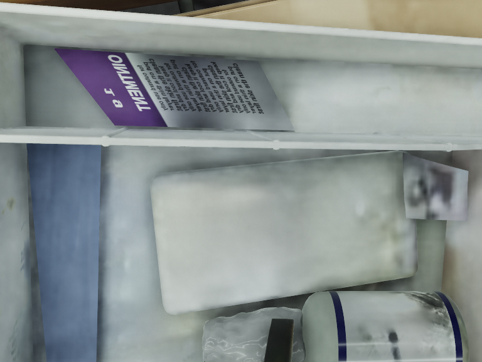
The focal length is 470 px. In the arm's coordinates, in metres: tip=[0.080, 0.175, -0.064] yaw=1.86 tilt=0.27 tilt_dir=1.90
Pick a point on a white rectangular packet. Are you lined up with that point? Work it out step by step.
White rectangular packet: pixel (245, 225)
Going straight down, the gripper lands at: (357, 313)
Error right in the picture ≈ -0.046 m
Error up in the picture ≈ 0.037 m
Picture right, in the arm's axes = (cos(yaw), sin(yaw)) = (cos(1.86), sin(1.86)) = (-0.285, 0.958)
Picture up, in the arm's axes = (-sin(yaw), cos(yaw)) = (-0.958, -0.285)
Move = error right × picture right + error up × picture up = -0.046 × (-0.285, 0.958) + 0.037 × (-0.958, -0.285) = (-0.022, -0.055) m
New position = tip + move = (0.080, 0.175) + (-0.022, -0.055) = (0.058, 0.120) m
Distance to move = √((-0.022)² + (-0.055)²) = 0.059 m
Lined up (within 0.02 m)? 0.059 ≥ 0.02, so no
